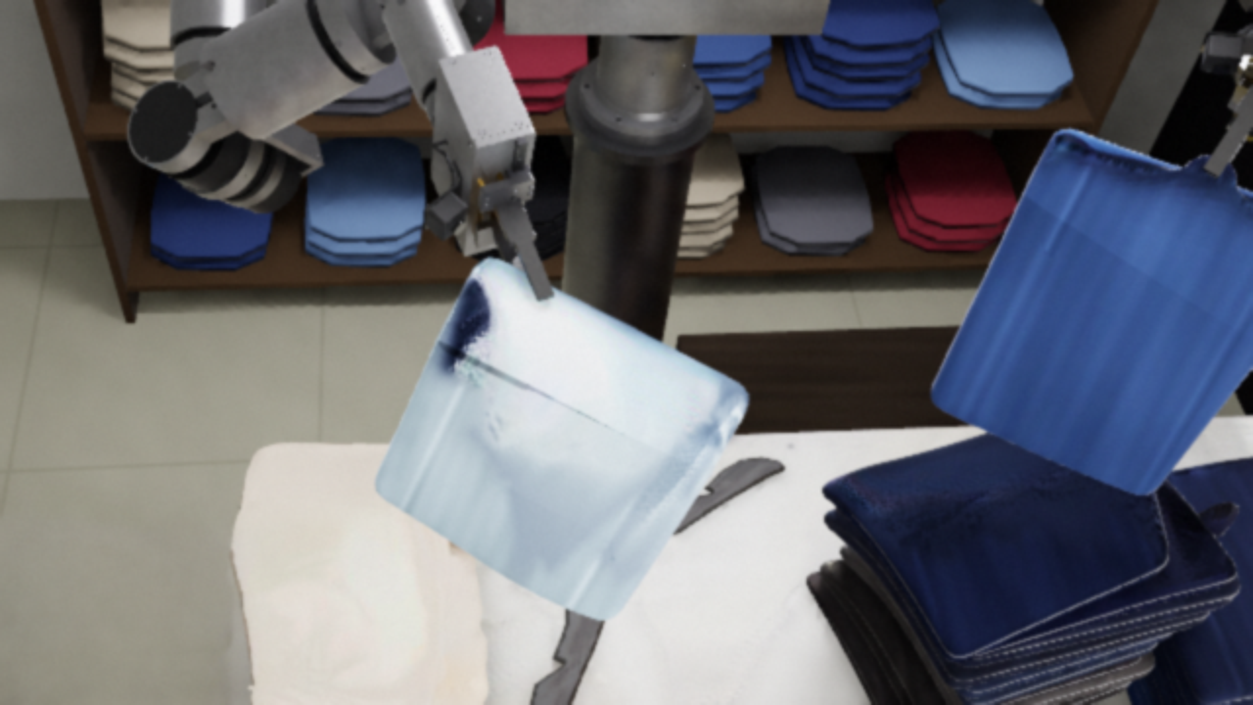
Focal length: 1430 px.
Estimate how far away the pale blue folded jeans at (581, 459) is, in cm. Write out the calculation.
Actual span ≈ 19.7 cm
Edge pixels: (421, 375), (684, 513)
Span in pixels = √((684 − 421)² + (513 − 375)²) = 297 px
Depth = focal length × actual span / span in pixels = 1430 × 19.7 / 297 = 94.9 cm
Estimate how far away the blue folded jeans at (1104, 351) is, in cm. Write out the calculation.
Actual span ≈ 23.9 cm
Edge pixels: (1053, 460), (1195, 158)
Span in pixels = √((1195 − 1053)² + (460 − 158)²) = 334 px
Depth = focal length × actual span / span in pixels = 1430 × 23.9 / 334 = 102.3 cm
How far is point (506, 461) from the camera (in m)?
0.951
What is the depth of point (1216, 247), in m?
0.983
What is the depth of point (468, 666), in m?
1.279
